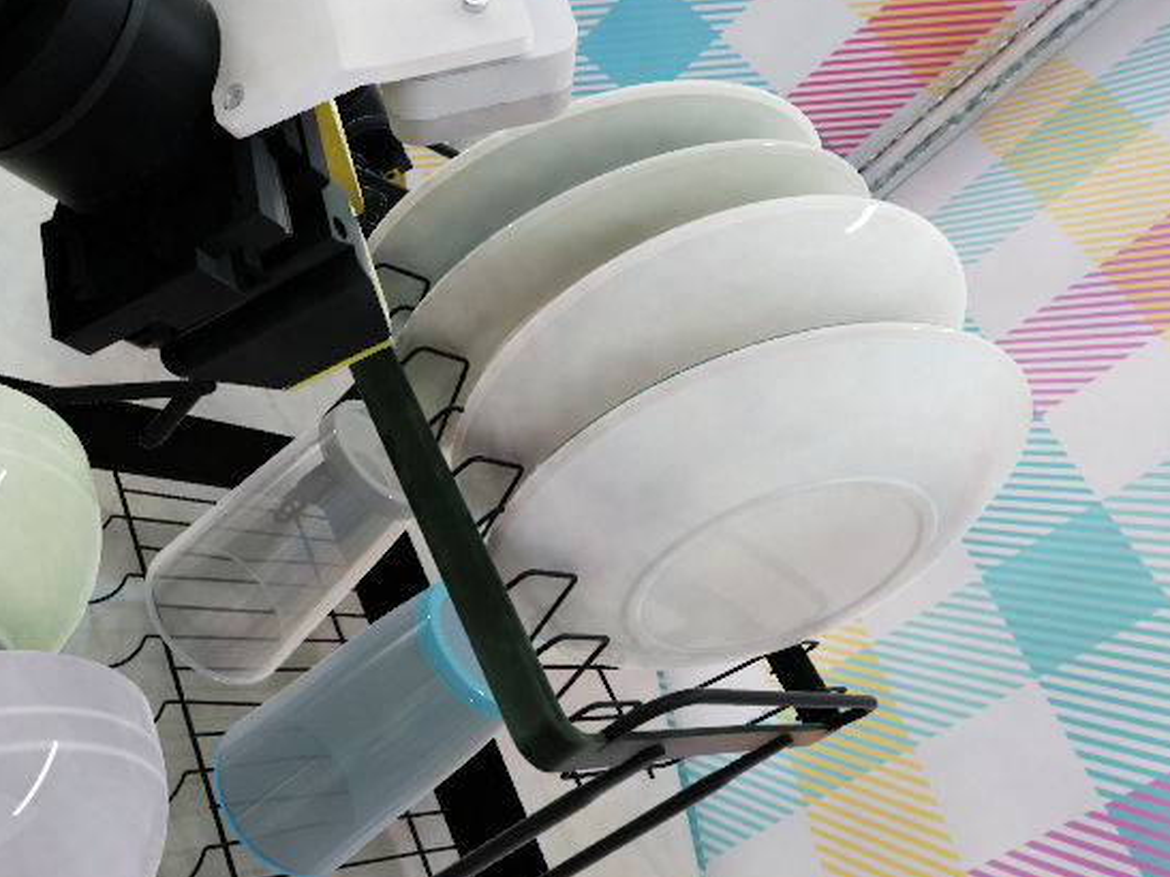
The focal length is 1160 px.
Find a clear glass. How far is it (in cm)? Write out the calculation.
Position in the image: (251, 614)
Edges: (235, 488), (335, 606)
Size in the image = √((335 - 235)² + (606 - 488)²) = 155 px
Physical size ≈ 7.4 cm
Distance from the camera = focal length · physical size / size in the image = 1160 · 7.4 / 155 = 55.4 cm
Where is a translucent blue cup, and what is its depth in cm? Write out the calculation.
Position in the image: (403, 698)
Edges: (310, 668), (410, 806)
Size in the image = √((410 - 310)² + (806 - 668)²) = 170 px
Physical size ≈ 7.4 cm
Distance from the camera = focal length · physical size / size in the image = 1160 · 7.4 / 170 = 50.5 cm
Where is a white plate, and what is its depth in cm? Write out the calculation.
Position in the image: (691, 475)
Edges: (577, 582), (1024, 376)
Size in the image = √((1024 - 577)² + (582 - 376)²) = 492 px
Physical size ≈ 15.7 cm
Distance from the camera = focal length · physical size / size in the image = 1160 · 15.7 / 492 = 37.0 cm
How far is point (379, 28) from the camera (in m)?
0.24
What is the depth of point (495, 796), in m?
0.60
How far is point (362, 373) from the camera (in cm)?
41.2
